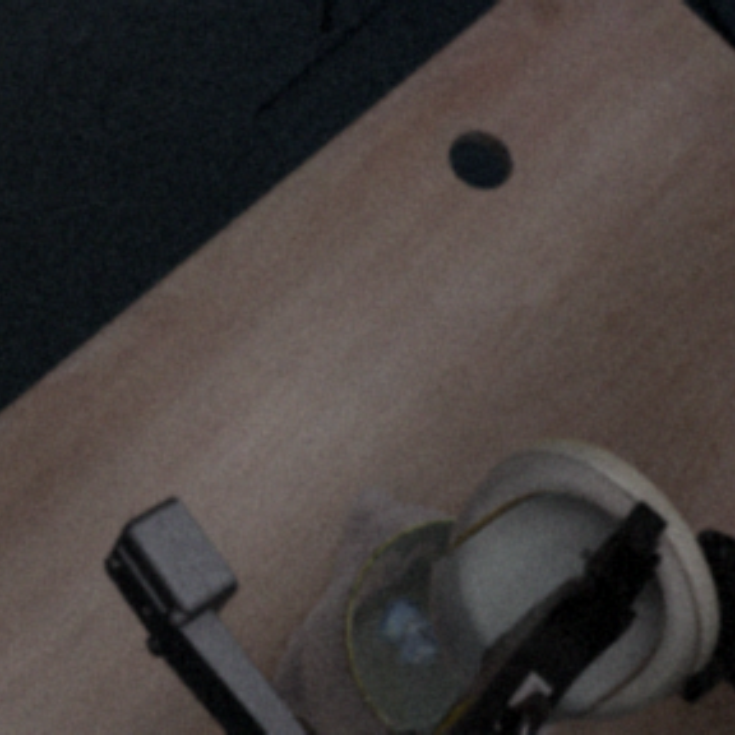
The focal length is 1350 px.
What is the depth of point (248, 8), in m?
1.732
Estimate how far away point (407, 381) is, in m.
0.942
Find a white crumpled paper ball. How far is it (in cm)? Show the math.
Pixel: (399, 626)
Edges: (388, 606), (433, 662)
Size in pixels = √((433 − 388)² + (662 − 606)²) = 72 px
True size ≈ 4.5 cm
Distance from the camera = focal length × true size ÷ size in pixels = 1350 × 4.5 ÷ 72 = 84.4 cm
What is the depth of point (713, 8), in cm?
188.3
